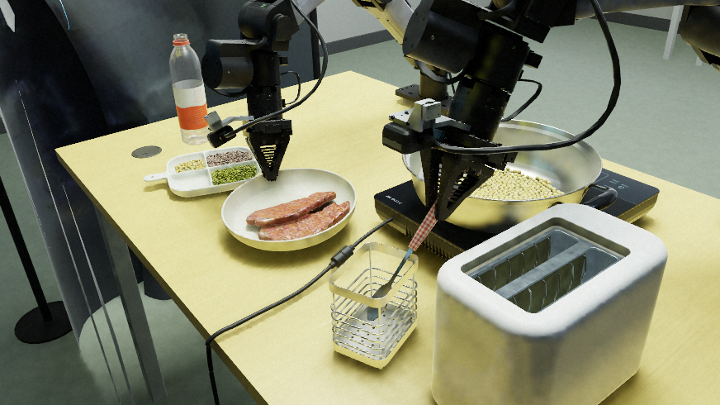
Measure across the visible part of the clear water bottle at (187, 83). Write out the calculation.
Physical size ≈ 22.5 cm
Endpoints: (179, 34), (198, 145)
Size in pixels = √((198 - 179)² + (145 - 34)²) = 113 px
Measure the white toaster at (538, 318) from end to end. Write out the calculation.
Physical size ≈ 27.1 cm
Endpoints: (437, 403), (645, 230)
Size in pixels = √((645 - 437)² + (403 - 230)²) = 271 px
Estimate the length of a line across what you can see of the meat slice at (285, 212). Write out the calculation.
Physical size ≈ 14.6 cm
Endpoints: (247, 224), (336, 197)
Size in pixels = √((336 - 247)² + (224 - 197)²) = 93 px
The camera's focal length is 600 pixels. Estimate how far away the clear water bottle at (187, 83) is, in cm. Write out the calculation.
Distance from the camera = focal length × physical size / size in pixels = 600 × 22.5 / 113 = 119.5 cm
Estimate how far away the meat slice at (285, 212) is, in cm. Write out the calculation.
Distance from the camera = focal length × physical size / size in pixels = 600 × 14.6 / 93 = 94.2 cm
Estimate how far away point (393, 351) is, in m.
0.687
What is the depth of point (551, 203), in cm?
76.0
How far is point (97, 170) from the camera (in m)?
1.173
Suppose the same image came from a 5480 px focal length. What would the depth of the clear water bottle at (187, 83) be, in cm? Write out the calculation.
Distance from the camera = focal length × physical size / size in pixels = 5480 × 22.5 / 113 = 1091.2 cm
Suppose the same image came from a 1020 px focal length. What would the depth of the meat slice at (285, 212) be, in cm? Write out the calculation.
Distance from the camera = focal length × physical size / size in pixels = 1020 × 14.6 / 93 = 160.1 cm
